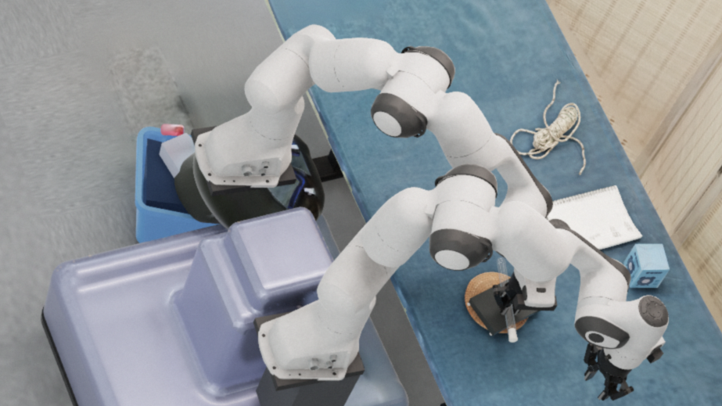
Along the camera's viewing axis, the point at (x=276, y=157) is 4.48 m out.
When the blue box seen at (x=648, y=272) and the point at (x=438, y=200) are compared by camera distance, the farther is the blue box seen at (x=648, y=272).
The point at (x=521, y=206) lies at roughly 3.79 m from the camera.
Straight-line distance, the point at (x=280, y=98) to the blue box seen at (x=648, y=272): 0.99 m.
